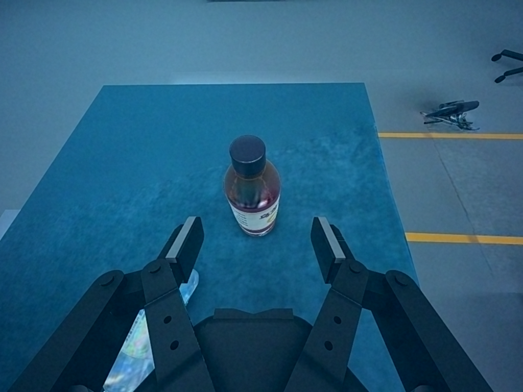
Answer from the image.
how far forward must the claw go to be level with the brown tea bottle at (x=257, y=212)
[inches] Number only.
2.2
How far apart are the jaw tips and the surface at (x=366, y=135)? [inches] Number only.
15.3
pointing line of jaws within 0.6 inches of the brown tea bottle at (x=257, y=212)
Nope
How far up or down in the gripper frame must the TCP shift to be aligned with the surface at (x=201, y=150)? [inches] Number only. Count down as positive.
+1.2
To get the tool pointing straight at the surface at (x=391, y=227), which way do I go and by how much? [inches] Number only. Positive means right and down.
[+8.9, +4.7]
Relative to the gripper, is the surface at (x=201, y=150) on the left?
Yep
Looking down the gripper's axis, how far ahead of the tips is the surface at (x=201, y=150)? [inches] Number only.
10.9
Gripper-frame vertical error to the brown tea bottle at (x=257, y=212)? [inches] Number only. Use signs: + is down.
+1.2
